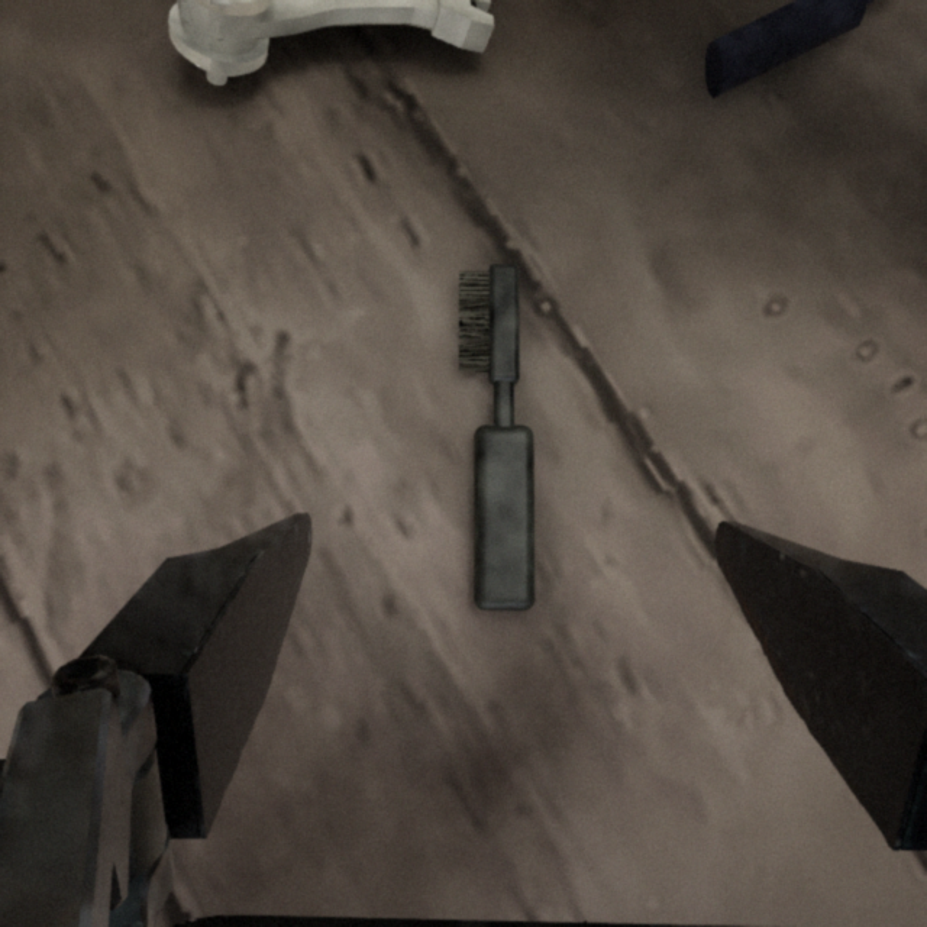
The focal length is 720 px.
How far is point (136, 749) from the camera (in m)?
0.063
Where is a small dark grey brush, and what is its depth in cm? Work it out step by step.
Position in the image: (503, 533)
Endpoints: (488, 268), (509, 610)
Size in the image = √((509 − 488)² + (610 − 268)²) = 343 px
Physical size ≈ 9.8 cm
Depth = focal length × physical size / size in the image = 720 × 9.8 / 343 = 20.6 cm
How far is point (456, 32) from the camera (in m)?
0.213
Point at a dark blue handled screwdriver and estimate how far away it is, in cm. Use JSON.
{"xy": [782, 42], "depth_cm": 21.9}
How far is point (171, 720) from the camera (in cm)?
7.2
